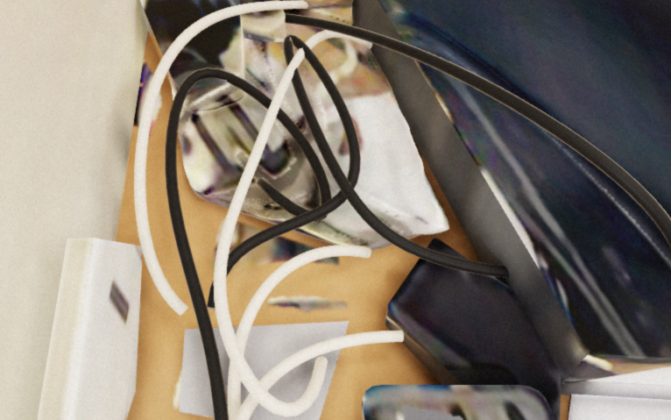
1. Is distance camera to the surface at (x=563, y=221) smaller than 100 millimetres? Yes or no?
no
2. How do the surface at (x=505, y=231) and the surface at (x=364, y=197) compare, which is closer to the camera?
The surface at (x=505, y=231), it seems.
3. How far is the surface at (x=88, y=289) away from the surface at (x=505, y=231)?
About 196 millimetres apart.
